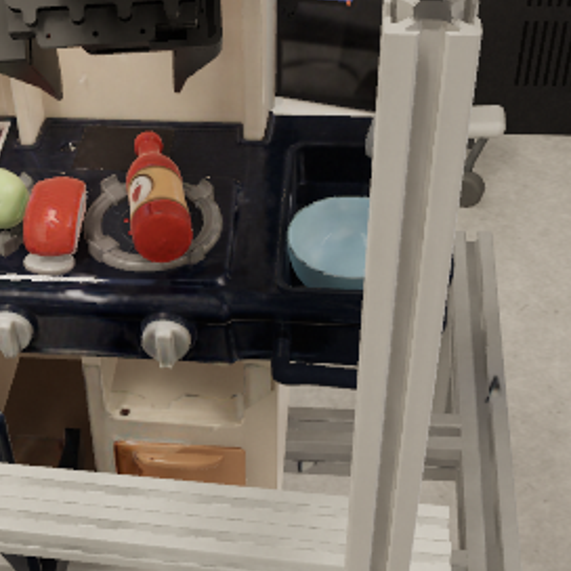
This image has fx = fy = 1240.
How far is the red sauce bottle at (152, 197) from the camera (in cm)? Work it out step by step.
Actual size ≈ 3.0 cm
Edge pixels: (130, 200), (184, 193)
Size in pixels = √((184 − 130)² + (200 − 193)²) = 54 px
Depth = focal length × actual size / size in pixels = 1240 × 3.0 / 54 = 68.9 cm
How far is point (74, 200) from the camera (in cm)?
68.9
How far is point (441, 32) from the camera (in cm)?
25.4
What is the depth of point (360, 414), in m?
0.332
